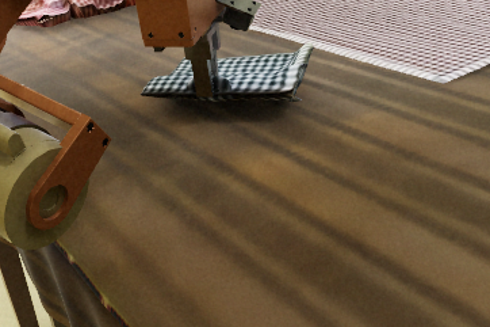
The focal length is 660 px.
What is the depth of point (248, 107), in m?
0.672
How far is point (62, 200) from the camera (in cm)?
35.5
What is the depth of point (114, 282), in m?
0.443
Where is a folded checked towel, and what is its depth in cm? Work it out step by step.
Position in the image: (234, 76)
Edge pixels: (142, 91), (305, 71)
Span in the image = sqrt((305 - 142)^2 + (91 - 71)^2) = 164 px
True span ≈ 16.2 cm
Distance = focal length * true span / span in the image = 660 * 16.2 / 164 = 65.2 cm
